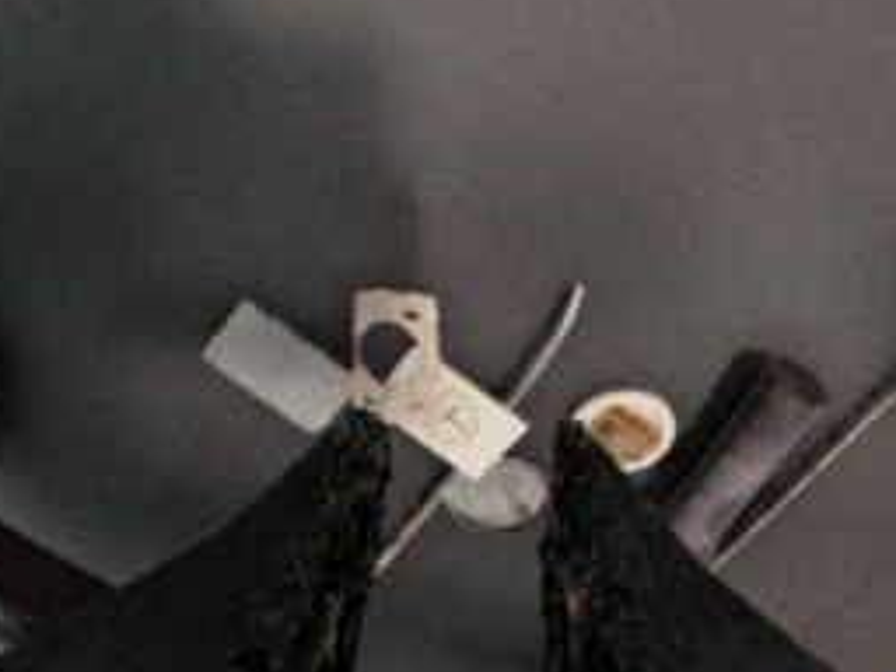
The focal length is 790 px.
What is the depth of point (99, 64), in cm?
13.5
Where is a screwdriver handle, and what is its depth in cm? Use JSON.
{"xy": [747, 449], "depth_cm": 14.3}
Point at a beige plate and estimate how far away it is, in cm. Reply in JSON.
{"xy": [397, 411], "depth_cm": 15.6}
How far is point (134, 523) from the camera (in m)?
0.188
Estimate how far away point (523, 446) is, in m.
0.164
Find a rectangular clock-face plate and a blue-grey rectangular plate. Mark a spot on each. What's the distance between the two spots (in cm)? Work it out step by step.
Rectangular clock-face plate: at (474, 442), depth ≈ 15.6 cm
Blue-grey rectangular plate: at (306, 386), depth ≈ 15.8 cm
Gap in the image plane ≈ 3.6 cm
Depth gap = 15.8 − 15.6 = 0.2 cm
Distance = √(gap in the image plane² + depth gap²) = √(3.6² + 0.2²) = 3.6 cm
